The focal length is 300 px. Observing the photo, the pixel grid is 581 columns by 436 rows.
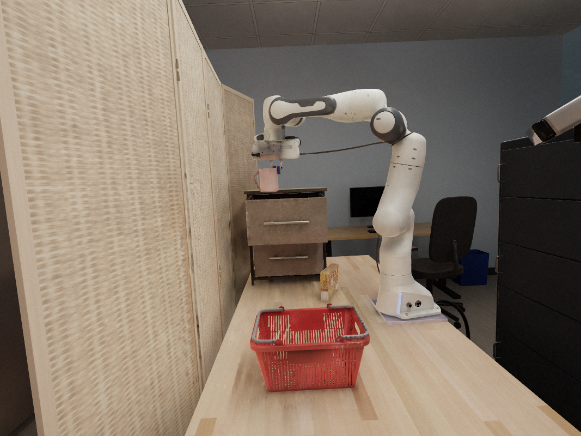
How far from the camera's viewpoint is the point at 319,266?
1.532 m

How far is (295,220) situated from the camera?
129.2 centimetres

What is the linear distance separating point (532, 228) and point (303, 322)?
0.758 metres

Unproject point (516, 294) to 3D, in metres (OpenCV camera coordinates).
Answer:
(0.755, 0.254, 1.010)

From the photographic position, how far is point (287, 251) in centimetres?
151.8

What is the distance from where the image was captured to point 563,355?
844 mm

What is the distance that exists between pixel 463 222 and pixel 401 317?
73.12 inches

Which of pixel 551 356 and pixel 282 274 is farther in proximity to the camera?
pixel 282 274

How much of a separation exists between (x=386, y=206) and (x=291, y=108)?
0.487m

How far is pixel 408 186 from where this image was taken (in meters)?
1.012

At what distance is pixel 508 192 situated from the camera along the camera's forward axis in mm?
1023

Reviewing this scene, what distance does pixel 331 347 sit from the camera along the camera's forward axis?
0.677 meters

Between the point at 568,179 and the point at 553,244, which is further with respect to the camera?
the point at 553,244

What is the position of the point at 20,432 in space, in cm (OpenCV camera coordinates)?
(-147.1, 117.0, 167.6)

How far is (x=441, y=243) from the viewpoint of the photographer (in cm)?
250.5

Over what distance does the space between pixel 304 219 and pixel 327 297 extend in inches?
13.38

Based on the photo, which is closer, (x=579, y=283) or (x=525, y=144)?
(x=579, y=283)
